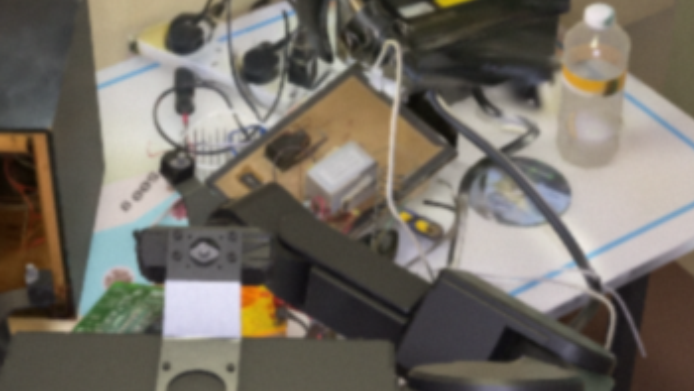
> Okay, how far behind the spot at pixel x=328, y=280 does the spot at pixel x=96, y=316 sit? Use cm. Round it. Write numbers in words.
Thirty-five centimetres.
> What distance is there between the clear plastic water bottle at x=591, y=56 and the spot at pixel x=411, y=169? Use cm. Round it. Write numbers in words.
Twenty-four centimetres.
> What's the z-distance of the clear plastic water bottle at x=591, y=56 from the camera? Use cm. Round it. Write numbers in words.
Two hundred fifteen centimetres.
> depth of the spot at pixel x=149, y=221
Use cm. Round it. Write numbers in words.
Two hundred sixteen centimetres.
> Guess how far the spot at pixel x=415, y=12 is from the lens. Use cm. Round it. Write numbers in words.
Two hundred twenty-three centimetres.
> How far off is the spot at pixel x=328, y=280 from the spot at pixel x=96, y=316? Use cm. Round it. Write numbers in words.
Forty-three centimetres.
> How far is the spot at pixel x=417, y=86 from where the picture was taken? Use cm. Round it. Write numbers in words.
Two hundred twenty-eight centimetres.
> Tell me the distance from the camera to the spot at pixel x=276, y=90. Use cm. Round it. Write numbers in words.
Two hundred thirty-one centimetres.
